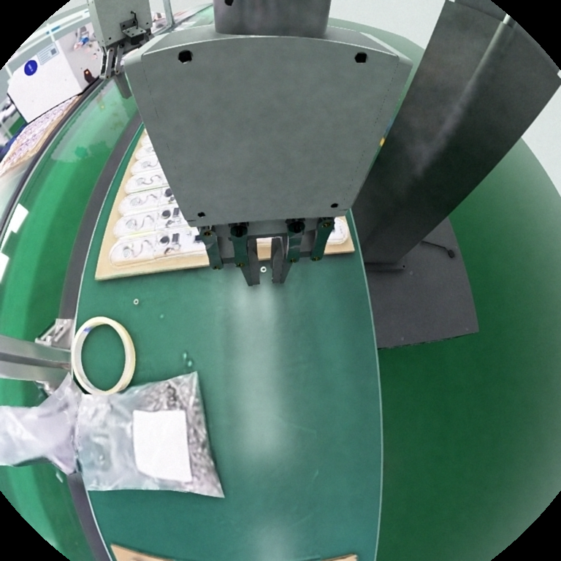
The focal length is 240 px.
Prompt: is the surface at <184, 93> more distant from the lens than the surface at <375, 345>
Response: no

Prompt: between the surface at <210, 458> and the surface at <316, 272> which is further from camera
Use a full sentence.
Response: Of the surface at <210, 458> and the surface at <316, 272>, the more remote from the camera is the surface at <316, 272>.

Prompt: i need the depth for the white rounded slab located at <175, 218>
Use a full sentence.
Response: The photo places the white rounded slab located at <175, 218> at a depth of 25.4 cm.

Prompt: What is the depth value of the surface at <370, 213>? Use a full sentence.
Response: Seen from the camera, the surface at <370, 213> lies at a depth of 46.5 cm.

